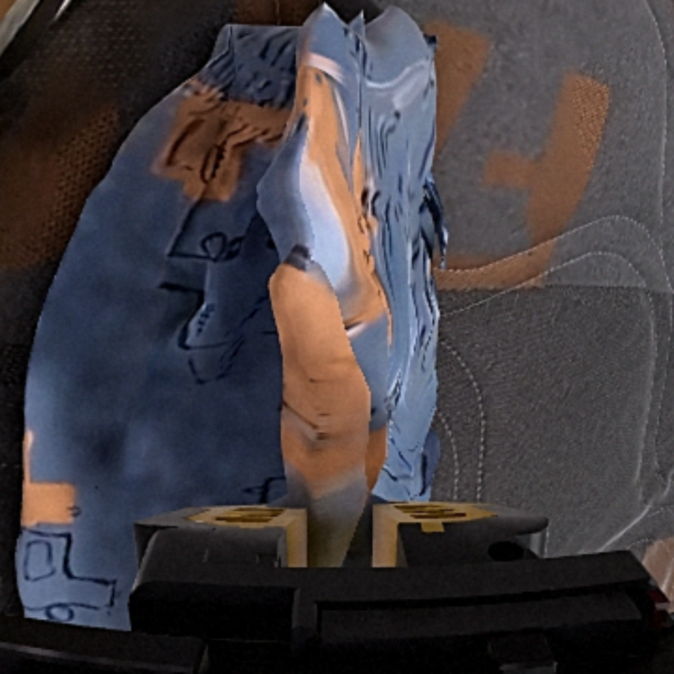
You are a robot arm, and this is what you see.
Q1. What's the extra depth of the surface at (205, 135) beyond the blue patterned pants seen at (300, 339) (millimeters)?
A1. It's 61 mm farther away.

Q2. From the camera, how far is the surface at (390, 218) (millimeters)?
A2. 212 mm from the camera.

Q3. Pick the farther one: the surface at (407, 180) or the surface at (620, 600).
A3. The surface at (407, 180) lies farther out.

Q4. what is distance of the surface at (437, 579) to the camera
In millimeters, please.
A4. Around 90 mm.

